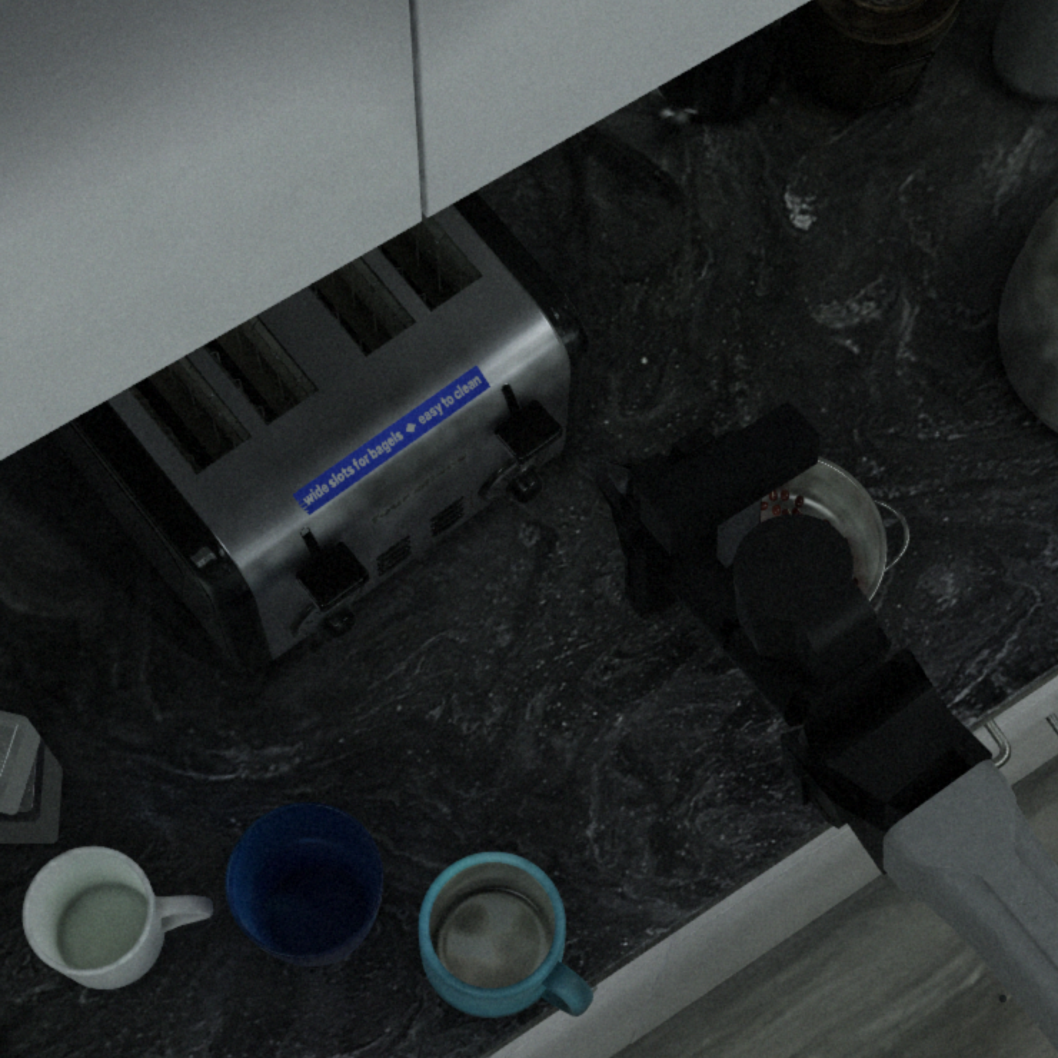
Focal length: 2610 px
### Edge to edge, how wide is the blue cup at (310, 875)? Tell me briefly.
roughly 0.09 m

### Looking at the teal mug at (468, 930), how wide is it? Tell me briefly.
Approximately 0.08 m.

